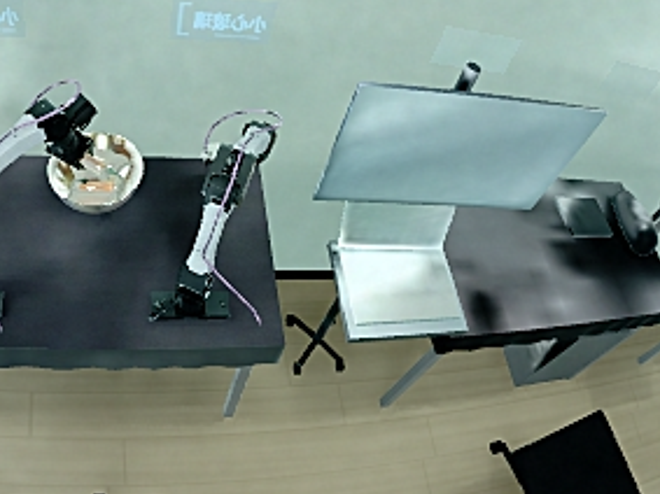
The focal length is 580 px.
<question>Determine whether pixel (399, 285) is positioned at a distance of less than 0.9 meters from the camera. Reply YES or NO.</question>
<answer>NO</answer>
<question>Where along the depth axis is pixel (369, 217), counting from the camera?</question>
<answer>1.55 meters</answer>
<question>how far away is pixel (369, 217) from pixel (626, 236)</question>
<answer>1.24 meters</answer>
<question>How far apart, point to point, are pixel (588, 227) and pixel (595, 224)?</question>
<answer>0.05 meters</answer>
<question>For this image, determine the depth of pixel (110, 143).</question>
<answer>1.66 meters</answer>
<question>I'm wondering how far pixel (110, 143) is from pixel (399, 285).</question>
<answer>0.95 meters</answer>
